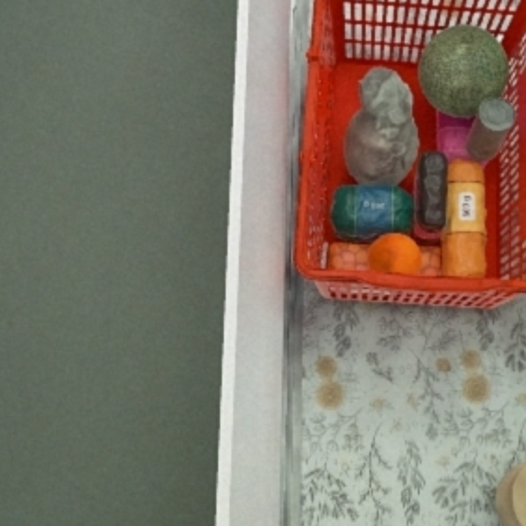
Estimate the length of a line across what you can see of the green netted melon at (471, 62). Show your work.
Actual size ≈ 12.6 cm
Endpoints: (425, 96), (499, 43)
Size in the image = √((499 − 425)² + (96 − 43)²) = 91 px
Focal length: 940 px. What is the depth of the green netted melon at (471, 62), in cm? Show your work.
Depth = focal length × actual size ÷ size in the image = 940 × 12.6 ÷ 91 = 130.2 cm
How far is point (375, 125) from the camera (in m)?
1.25
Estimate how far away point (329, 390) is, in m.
1.30
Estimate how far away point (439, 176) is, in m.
1.30
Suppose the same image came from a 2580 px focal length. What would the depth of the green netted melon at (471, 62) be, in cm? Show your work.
Depth = focal length × actual size ÷ size in the image = 2580 × 12.6 ÷ 91 = 357.2 cm
